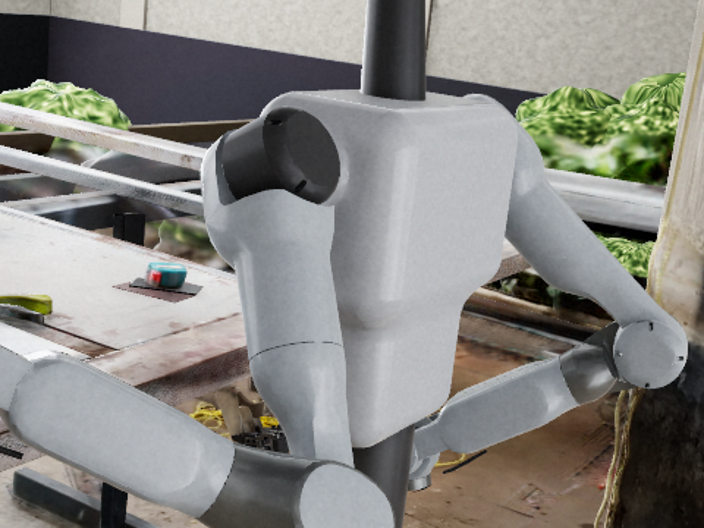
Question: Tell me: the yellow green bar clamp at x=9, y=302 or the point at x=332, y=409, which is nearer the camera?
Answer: the point at x=332, y=409

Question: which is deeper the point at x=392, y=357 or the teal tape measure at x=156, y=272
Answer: the teal tape measure at x=156, y=272

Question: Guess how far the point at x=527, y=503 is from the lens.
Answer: 3.39 m

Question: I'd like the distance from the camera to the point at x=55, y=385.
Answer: 0.85 m

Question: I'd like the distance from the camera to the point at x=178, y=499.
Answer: 0.89 m

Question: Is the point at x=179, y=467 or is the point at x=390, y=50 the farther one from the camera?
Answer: the point at x=390, y=50

